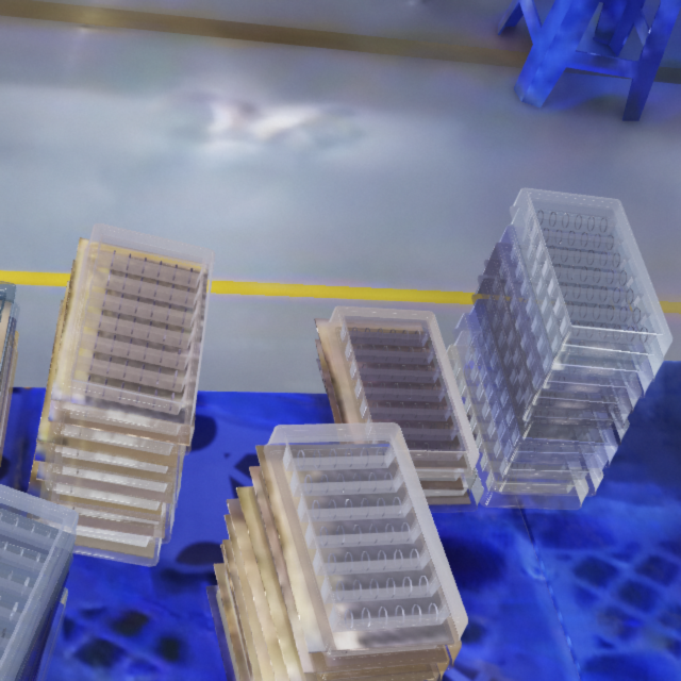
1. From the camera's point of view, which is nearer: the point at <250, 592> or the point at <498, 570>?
The point at <250, 592> is closer to the camera.
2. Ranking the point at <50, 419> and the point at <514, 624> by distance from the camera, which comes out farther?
My answer is the point at <514, 624>.
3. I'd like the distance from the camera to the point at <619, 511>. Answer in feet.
The point at <619, 511> sits about 9.2 feet away.
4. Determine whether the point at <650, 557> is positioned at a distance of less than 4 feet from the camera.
No
